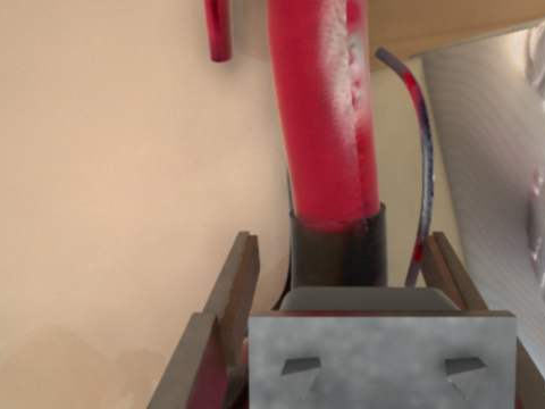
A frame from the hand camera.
You point straight at the point at [122, 399] after moving fourteen centimetres left and fifteen centimetres down.
Along the tool axis, the point at [122, 399] sits beyond the tool tip by five centimetres.
The side-to-side move that centers the gripper on the point at [22, 49] is fifteen centimetres left.
The point at [128, 11] is located fourteen centimetres from the end effector's fingertips.
Along the tool axis, the point at [22, 49] sits beyond the tool tip by nine centimetres.
Aligning the fingers with the point at [22, 49], as seen in the wrist camera, takes a vertical move of six centimetres up.
